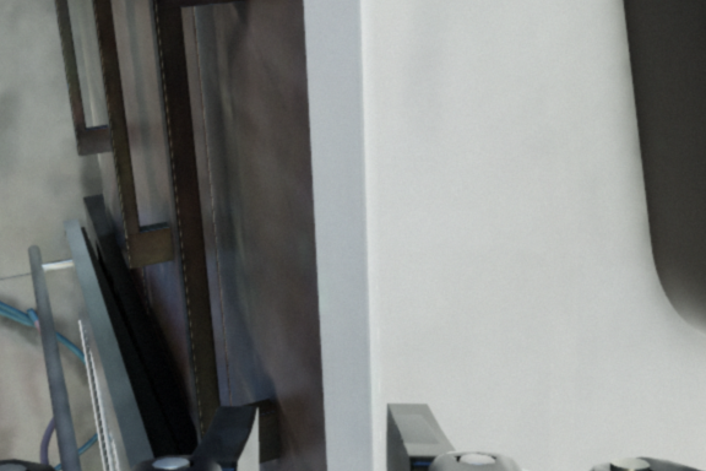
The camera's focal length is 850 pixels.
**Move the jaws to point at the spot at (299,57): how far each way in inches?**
0.3 in to the left / 3.6 in up

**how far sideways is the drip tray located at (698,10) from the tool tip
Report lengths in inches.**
3.3 in to the right

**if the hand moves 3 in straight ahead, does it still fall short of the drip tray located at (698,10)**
no

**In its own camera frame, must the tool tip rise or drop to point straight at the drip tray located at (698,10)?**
up

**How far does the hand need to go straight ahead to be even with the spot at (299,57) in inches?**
3.9 in

